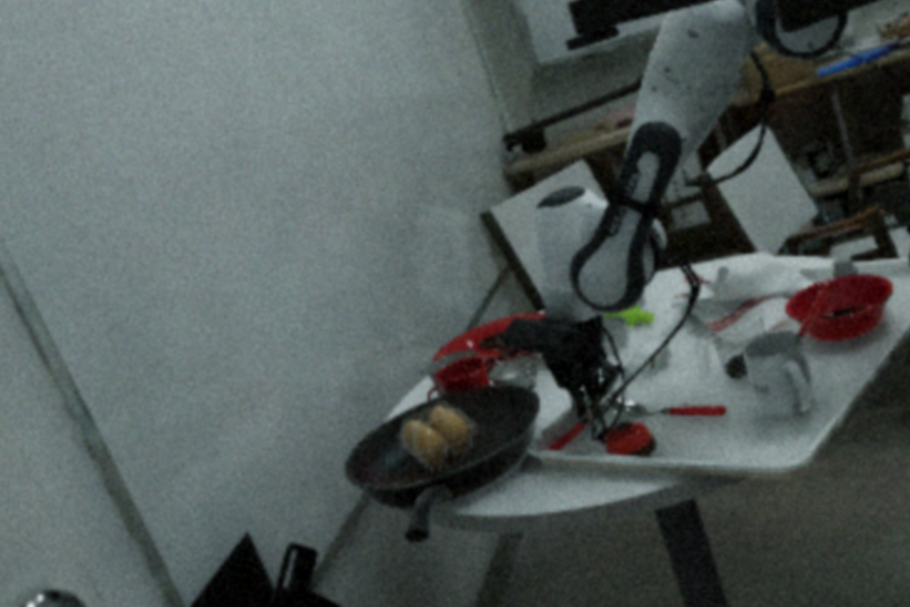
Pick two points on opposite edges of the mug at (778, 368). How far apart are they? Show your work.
True size ~ 12.3 cm
Edge pixels: (769, 333), (791, 417)
Apparent size = sqrt((791 - 769)**2 + (417 - 333)**2) = 87 px
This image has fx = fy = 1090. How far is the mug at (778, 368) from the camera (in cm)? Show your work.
Distance = focal length * true size / apparent size = 1090 * 12.3 / 87 = 154.1 cm
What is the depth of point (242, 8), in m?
2.070
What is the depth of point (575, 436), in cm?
161.5
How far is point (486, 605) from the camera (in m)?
2.539
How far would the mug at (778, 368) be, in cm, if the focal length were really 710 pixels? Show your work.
Distance = focal length * true size / apparent size = 710 * 12.3 / 87 = 100.4 cm
